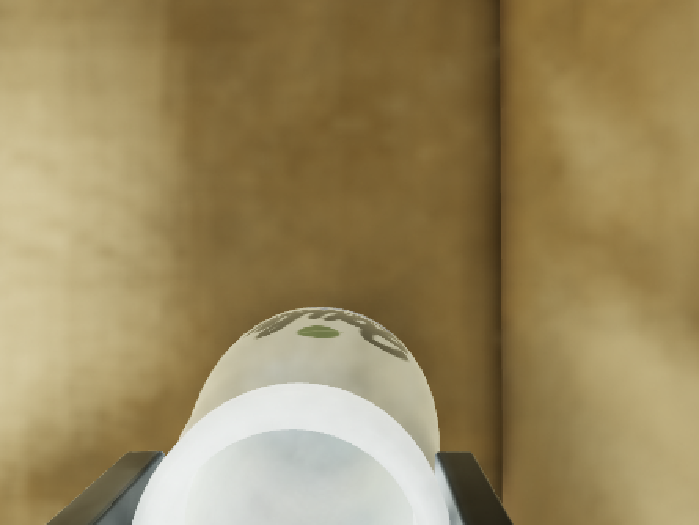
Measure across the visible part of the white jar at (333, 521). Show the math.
Actual size: about 5.1 cm
Opposite edges: (131, 521), (448, 521)
Size in the image = 448 - 131 = 317 px
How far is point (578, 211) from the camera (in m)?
0.154
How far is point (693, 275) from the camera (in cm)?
10.9
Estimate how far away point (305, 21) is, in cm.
20.8
